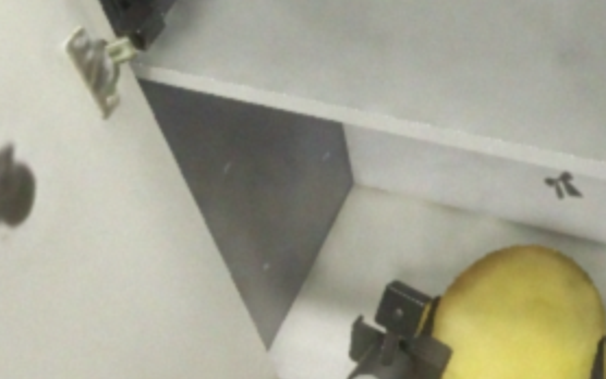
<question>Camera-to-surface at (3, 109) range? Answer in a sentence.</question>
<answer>The distance from the camera to the surface at (3, 109) is 442 mm.</answer>
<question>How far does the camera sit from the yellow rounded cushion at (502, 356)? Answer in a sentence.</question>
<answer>The yellow rounded cushion at (502, 356) lies at roughly 721 mm from the camera.</answer>
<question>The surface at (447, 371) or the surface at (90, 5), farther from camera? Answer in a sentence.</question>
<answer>Out of the surface at (447, 371) and the surface at (90, 5), the one further from the camera is the surface at (447, 371).</answer>
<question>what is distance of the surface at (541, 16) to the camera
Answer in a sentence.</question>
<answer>From the viewpoint of this photo, the surface at (541, 16) is 512 mm away.</answer>
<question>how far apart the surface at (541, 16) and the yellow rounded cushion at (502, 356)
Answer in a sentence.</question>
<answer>The distance separating the surface at (541, 16) and the yellow rounded cushion at (502, 356) is roughly 345 mm.</answer>
